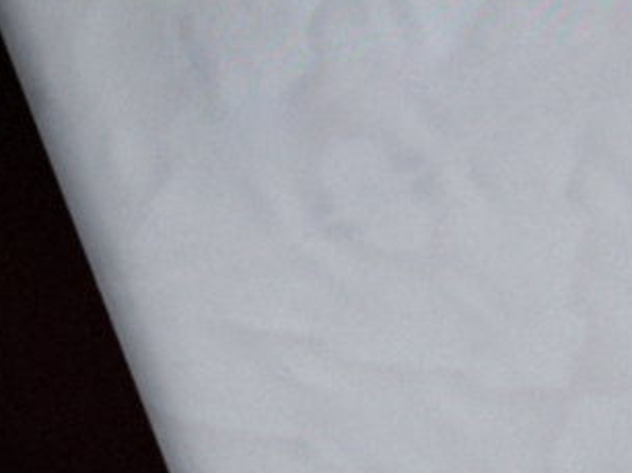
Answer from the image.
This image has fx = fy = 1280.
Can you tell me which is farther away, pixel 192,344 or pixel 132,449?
pixel 132,449
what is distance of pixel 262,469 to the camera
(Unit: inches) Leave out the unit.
19.6
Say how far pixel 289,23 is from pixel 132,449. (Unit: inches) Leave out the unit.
26.2
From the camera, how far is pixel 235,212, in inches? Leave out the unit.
19.2
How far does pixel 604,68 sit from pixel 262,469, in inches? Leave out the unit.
7.9
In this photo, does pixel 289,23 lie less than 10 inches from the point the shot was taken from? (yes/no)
No
